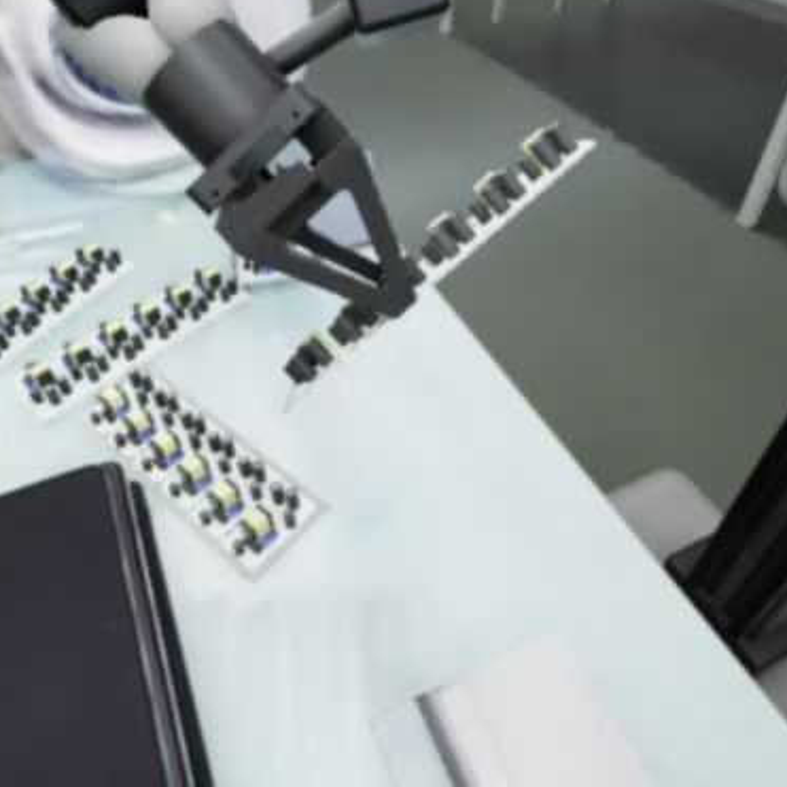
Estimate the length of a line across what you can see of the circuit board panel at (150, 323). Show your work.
Physical size: about 18.8 cm
Edge pixels: (21, 403), (229, 275)
Size in pixels = sqrt((229 - 21)^2 + (403 - 275)^2) = 244 px
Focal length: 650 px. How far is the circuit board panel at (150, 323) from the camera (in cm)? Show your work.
Distance from the camera = focal length * physical size / size in pixels = 650 * 18.8 / 244 = 50.1 cm
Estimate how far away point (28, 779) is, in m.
0.247
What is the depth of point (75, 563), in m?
0.312
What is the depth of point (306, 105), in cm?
25.3
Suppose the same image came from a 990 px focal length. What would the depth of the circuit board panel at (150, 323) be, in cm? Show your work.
Distance from the camera = focal length * physical size / size in pixels = 990 * 18.8 / 244 = 76.3 cm
